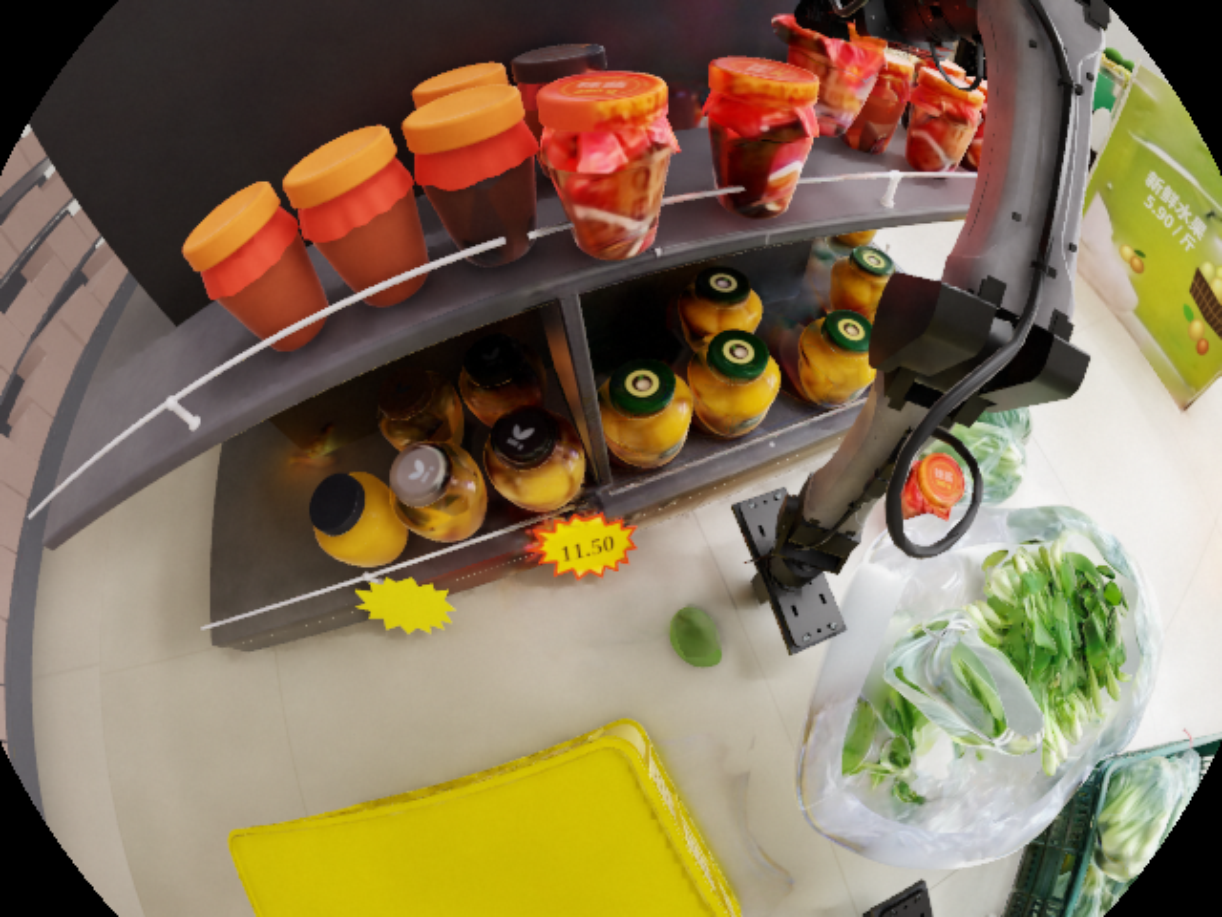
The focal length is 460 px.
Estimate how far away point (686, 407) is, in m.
0.587
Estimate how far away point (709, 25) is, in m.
0.346
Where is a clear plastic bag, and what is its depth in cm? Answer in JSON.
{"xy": [946, 627], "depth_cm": 42.5}
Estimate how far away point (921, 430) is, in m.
0.137
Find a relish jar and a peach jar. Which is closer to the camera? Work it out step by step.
Relish jar: at (268, 289), depth ≈ 26.4 cm
Peach jar: at (529, 461), depth ≈ 52.2 cm
Comparison: 26.4 < 52.2
Answer: relish jar
